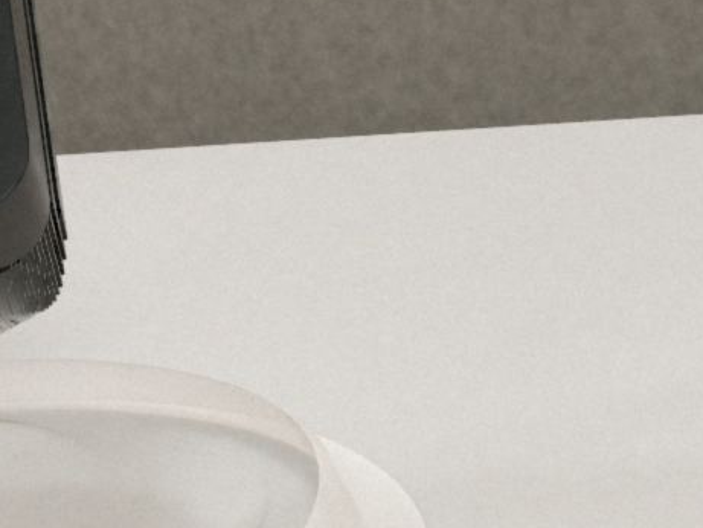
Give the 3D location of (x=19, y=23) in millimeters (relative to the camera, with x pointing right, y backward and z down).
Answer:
(-22, -153, -16)

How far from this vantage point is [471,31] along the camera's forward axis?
0.420 meters

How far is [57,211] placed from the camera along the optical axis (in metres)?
0.156

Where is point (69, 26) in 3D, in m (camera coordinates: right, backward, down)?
(-0.056, -0.459, -0.047)

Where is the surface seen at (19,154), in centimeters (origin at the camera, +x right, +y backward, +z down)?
(-2.1, -14.5, -0.7)

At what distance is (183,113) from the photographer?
0.453m

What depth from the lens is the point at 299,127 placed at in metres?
0.442

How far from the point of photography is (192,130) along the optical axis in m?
0.453

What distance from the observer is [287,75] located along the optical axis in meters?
0.440

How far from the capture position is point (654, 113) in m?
0.409

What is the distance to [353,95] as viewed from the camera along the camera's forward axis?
43.5 cm

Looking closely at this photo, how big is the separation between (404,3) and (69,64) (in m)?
0.076

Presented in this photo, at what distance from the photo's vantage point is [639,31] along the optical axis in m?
0.406
